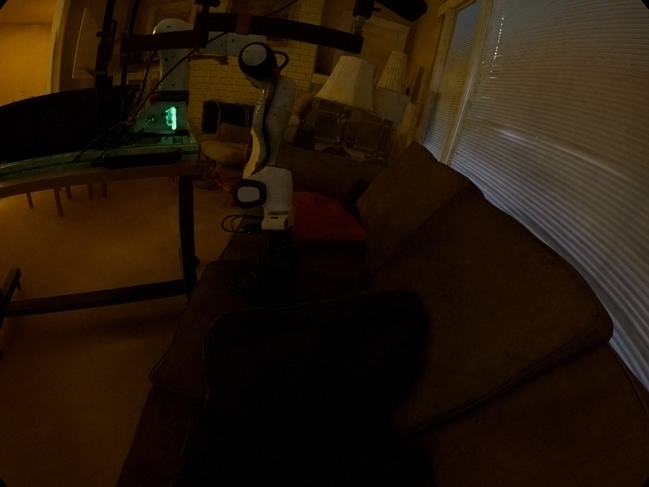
[request] How far away does the cushion at (454, 263) sit from the point where this was shot?
[reply] About 0.551 metres
[request] Looking at this photo, what's the depth of the tape roll at (231, 285)?
[reply] About 0.753 metres
[request] Where along the depth axis is the table lamp at (362, 88), counting from the camera?
[reply] About 1.708 metres
[request] Estimate the true distance between the tape roll at (231, 285) and the spot at pixel (377, 276).
[reply] About 0.446 metres
[request] The spot at pixel (414, 4) is how far from the camera?
[reply] About 0.286 metres
[request] Say which is nearer to the lens: the spot at pixel (114, 262) or the spot at pixel (222, 204).
[reply] The spot at pixel (114, 262)
[request] How far away from the viewer does the spot at pixel (495, 448) sit?
[reply] About 0.270 metres
